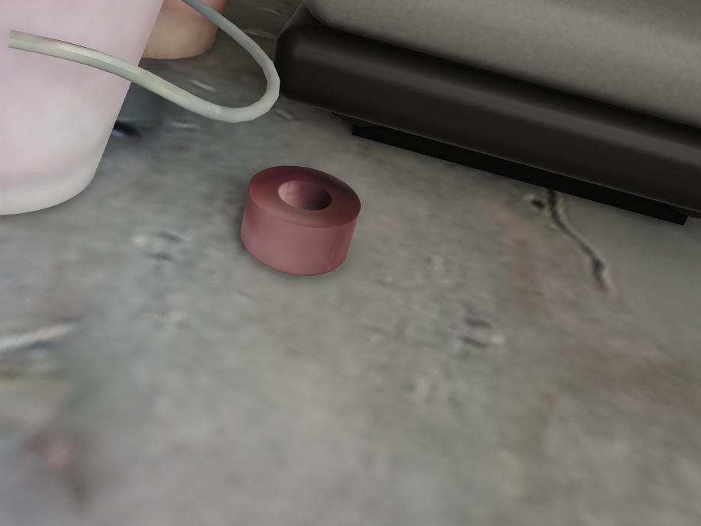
depth from camera for point (433,67)
Answer in inches. approx. 26.3 inches
depth from camera for point (419,209)
Answer in inches. approx. 28.0 inches
depth from camera for the red roll at (282,220)
Answer in inches. approx. 22.3 inches
depth from camera for point (121,446)
Answer in inches. approx. 17.3 inches
depth from camera for point (68,157)
Answer in inches. approx. 22.6 inches
depth from camera for point (362,447)
Answer in inches. approx. 18.7 inches
